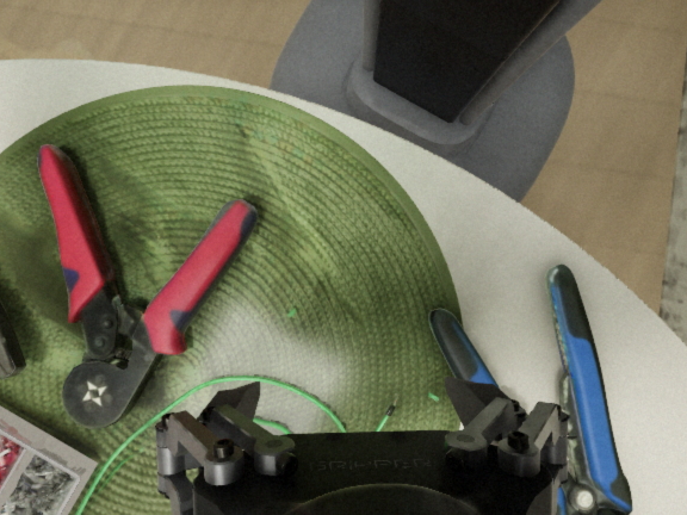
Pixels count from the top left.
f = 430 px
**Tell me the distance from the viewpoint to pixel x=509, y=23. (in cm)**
38.1 cm

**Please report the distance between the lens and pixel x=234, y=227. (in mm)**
265 mm

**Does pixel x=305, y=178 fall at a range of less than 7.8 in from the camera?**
no

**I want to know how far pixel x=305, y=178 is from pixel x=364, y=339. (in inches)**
4.6 in

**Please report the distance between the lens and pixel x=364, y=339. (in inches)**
11.3 in

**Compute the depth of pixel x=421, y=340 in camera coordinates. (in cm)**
28.8 cm

